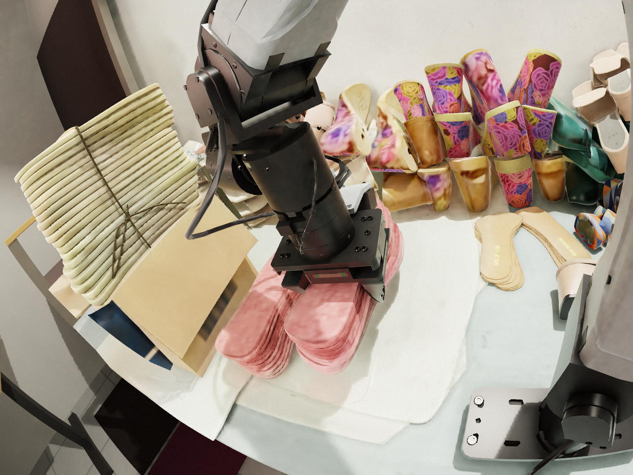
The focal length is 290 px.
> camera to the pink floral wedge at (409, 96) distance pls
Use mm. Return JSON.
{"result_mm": 460}
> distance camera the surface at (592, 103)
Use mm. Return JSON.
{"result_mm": 326}
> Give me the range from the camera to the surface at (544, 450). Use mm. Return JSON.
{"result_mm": 137}
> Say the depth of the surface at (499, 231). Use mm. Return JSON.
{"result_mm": 395}
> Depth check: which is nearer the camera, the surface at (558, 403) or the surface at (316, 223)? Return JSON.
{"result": "surface at (558, 403)"}
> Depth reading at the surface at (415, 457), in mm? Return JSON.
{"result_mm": 202}
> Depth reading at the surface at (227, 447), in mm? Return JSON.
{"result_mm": 903}
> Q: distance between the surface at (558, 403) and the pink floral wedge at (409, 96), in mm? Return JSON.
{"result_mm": 502}
